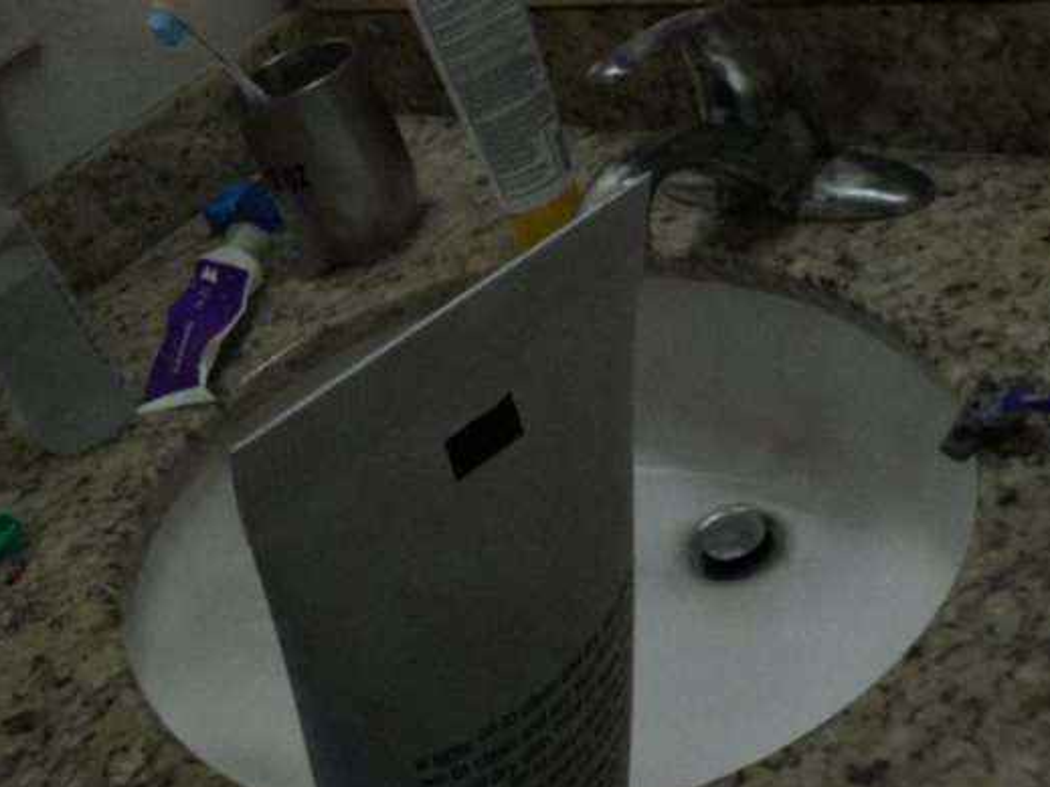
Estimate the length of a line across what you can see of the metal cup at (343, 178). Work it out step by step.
Physical span ≈ 13.0 cm
Edges: (281, 55), (378, 248)
Span in the image = √((378 − 281)² + (248 − 55)²) = 216 px
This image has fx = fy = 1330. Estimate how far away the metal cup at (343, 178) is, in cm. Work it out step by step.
Distance from the camera = focal length × physical span ÷ span in the image = 1330 × 13.0 ÷ 216 = 80.0 cm
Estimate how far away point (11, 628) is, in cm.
63.1
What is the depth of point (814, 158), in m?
0.648
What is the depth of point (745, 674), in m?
0.635
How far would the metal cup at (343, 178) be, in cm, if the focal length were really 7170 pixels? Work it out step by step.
Distance from the camera = focal length × physical span ÷ span in the image = 7170 × 13.0 ÷ 216 = 431.5 cm
